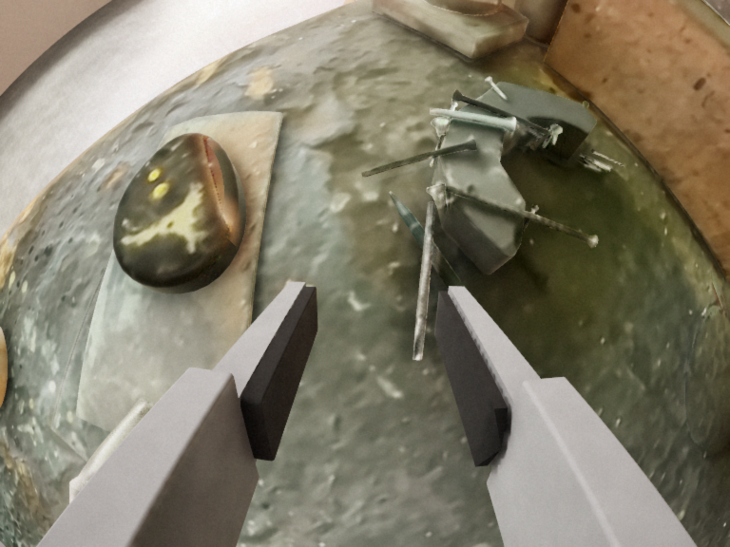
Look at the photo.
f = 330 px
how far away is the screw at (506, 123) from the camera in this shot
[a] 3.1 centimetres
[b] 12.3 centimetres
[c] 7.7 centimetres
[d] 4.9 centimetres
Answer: b
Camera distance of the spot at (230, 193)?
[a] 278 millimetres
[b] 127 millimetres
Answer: b
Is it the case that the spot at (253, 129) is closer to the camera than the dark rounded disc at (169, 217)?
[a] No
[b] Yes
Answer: a
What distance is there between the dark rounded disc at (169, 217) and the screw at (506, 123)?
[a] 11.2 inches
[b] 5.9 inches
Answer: b
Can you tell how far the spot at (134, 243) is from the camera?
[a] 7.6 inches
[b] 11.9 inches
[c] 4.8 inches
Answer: c
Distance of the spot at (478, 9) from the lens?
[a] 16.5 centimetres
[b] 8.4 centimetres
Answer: a
